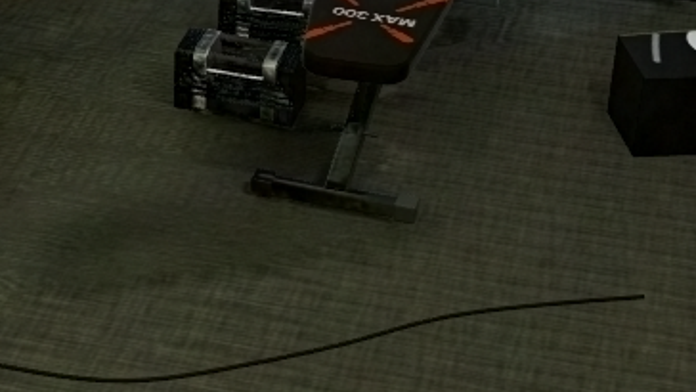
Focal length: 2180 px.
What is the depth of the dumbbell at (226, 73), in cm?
529.4
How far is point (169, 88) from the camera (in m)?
5.39
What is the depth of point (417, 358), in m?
4.37
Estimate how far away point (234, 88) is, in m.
5.22
